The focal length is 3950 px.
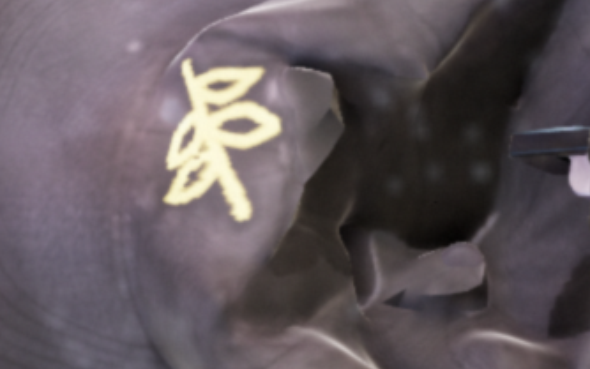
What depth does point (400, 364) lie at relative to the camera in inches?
47.30

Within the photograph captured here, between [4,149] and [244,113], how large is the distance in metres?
0.08

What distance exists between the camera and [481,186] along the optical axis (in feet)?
4.00

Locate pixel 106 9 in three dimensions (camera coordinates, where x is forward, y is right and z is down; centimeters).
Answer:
(121.4, -5.8, -5.4)

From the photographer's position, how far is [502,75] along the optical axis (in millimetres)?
1209

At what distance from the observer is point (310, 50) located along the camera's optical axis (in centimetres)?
117.5

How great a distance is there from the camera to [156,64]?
1.19 metres

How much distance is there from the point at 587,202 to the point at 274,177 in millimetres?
99

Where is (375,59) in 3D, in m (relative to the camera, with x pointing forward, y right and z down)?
(1.175, 0.024, -0.037)

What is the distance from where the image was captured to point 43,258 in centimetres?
119.0

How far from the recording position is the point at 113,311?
1.18 metres

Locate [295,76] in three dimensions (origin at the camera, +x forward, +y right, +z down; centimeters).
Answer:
(117.6, 0.0, -3.2)

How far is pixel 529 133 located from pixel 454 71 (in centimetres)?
5.6

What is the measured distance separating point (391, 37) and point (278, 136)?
0.147ft

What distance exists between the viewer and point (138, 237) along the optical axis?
3.852 ft

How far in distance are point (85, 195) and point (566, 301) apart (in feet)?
0.49

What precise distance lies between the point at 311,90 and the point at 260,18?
2.7 cm

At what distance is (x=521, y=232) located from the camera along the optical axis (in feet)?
3.99
